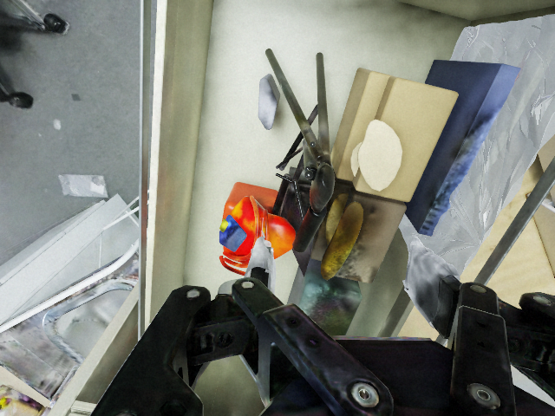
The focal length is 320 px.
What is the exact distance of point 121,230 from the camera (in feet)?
5.288

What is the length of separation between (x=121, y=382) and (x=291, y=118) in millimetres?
416

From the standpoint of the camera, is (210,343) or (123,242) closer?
(210,343)

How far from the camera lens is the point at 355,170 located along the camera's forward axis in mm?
381

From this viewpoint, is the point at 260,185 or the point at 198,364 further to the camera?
the point at 260,185

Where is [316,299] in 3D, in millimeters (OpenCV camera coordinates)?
(56, 131, 453)

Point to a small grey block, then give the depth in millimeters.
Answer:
(265, 84), 353 millimeters

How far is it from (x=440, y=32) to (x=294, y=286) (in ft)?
1.387

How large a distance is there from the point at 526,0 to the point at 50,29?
1657mm

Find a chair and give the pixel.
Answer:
(55,26)

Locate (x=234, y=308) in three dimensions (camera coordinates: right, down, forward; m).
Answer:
(-0.015, 0.035, 0.110)

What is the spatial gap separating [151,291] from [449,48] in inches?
19.15

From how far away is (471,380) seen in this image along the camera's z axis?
0.232 ft

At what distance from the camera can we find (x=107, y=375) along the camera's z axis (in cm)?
40.0

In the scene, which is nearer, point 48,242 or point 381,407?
point 381,407

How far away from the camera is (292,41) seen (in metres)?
0.406

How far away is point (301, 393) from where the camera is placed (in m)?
0.075

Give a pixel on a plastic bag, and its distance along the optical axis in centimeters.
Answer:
[80, 188], 169.5 centimeters

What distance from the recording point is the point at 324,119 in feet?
1.012

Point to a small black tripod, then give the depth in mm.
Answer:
(321, 151), 275 mm

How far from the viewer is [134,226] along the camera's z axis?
1.712m
